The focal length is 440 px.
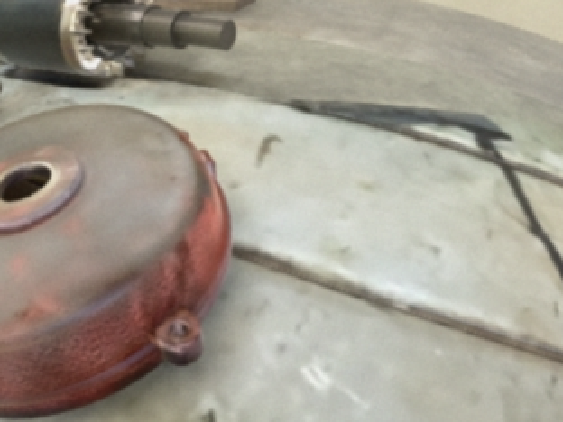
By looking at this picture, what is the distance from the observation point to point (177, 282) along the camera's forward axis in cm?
19.6

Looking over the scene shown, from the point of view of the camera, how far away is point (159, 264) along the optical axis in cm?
18.6

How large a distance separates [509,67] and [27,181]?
0.60 m

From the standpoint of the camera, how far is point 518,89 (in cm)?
48.5

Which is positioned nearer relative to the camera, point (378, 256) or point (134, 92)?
point (378, 256)

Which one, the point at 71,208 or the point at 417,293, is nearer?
the point at 71,208

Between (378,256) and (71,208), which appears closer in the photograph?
(71,208)

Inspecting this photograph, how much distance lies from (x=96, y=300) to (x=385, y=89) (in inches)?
14.60

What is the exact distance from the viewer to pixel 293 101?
410 mm

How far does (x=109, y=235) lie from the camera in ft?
0.63

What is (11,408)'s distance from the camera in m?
0.16

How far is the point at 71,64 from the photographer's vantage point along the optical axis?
0.40 m

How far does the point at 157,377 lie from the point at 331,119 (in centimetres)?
27.0

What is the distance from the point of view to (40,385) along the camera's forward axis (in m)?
0.16

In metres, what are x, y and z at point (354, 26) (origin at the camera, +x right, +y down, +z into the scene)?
(0.109, -0.275, 0.606)

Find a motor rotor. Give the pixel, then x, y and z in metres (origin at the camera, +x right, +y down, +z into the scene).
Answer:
(64, 20), at (-0.210, -0.191, 0.366)

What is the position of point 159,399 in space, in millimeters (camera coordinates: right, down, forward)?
(-58, 89, 188)

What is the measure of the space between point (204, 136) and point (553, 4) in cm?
87.0
